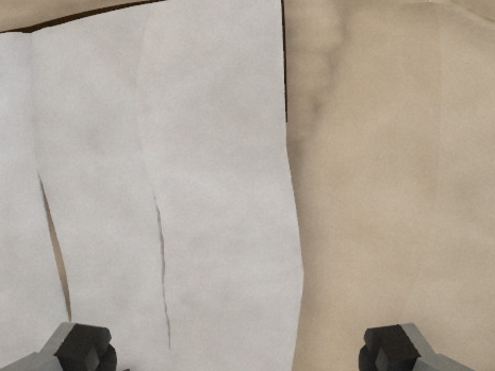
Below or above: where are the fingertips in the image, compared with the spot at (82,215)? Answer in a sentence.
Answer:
In the image, the fingertips are below the spot at (82,215).
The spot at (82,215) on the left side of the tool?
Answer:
yes
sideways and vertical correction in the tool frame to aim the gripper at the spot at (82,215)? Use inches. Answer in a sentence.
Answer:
The in-plane displacement from the gripper axis to the spot at (82,215) amounts to 3.0 in to the left and 0.8 in up.
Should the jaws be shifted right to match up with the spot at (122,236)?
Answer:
no
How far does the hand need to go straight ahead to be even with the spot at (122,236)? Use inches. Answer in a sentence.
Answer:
To be level with the spot at (122,236), the gripper must still advance 2.5 in.
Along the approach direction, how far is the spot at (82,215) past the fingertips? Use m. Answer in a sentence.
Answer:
The along-axis distance from the fingertips to the spot at (82,215) works out to 0.064 m.
